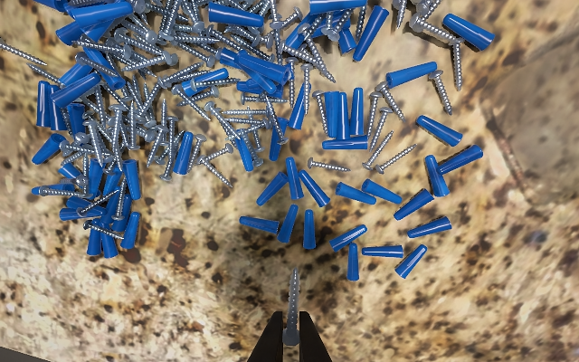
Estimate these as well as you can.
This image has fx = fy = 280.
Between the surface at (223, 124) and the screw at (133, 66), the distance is 59 mm.
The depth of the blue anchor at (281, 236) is 195 mm.
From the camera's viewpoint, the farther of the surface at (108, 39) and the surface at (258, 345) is the surface at (108, 39).
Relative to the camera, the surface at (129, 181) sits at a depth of 187 mm.
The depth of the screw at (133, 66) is 157 mm.
